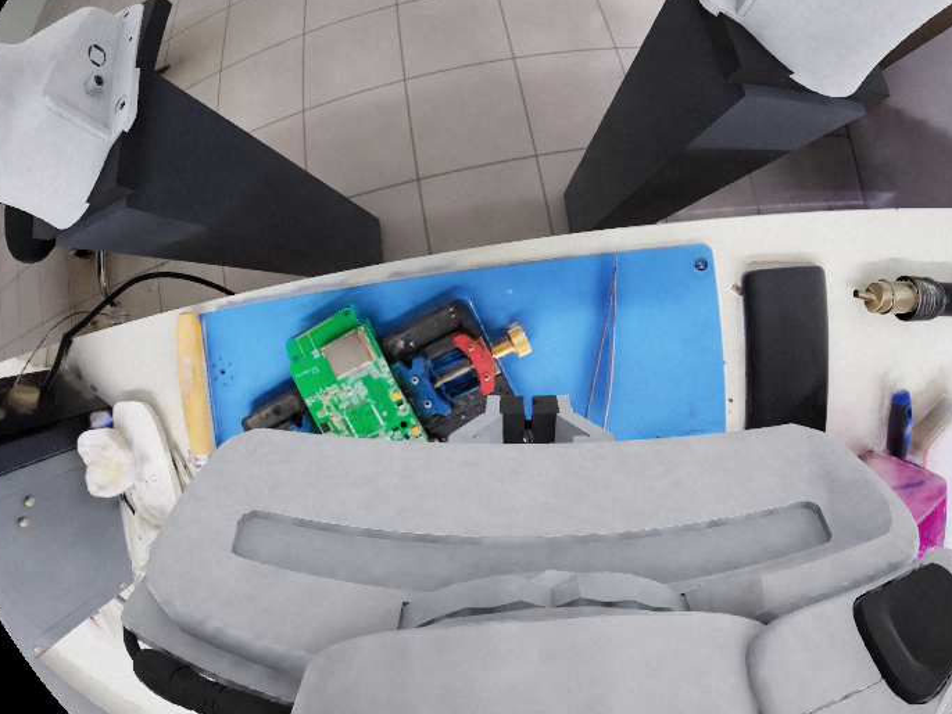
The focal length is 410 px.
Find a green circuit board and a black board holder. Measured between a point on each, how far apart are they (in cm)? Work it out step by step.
Green circuit board: pixel (354, 391), depth: about 20.5 cm
Black board holder: pixel (404, 347), depth: about 21.2 cm
Gap across the image: about 3.6 cm
Depth gap = 21.2 - 20.5 = 0.7 cm
Distance = sqrt(gap across the image^2 + depth gap^2) = sqrt(3.6^2 + 0.7^2) = 3.7 cm
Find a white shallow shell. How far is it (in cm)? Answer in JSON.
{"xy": [157, 474], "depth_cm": 21.4}
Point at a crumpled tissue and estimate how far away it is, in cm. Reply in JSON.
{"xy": [113, 445], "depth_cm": 19.4}
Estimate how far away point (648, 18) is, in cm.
101.7
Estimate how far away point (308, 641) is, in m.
0.050
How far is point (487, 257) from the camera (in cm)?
22.4
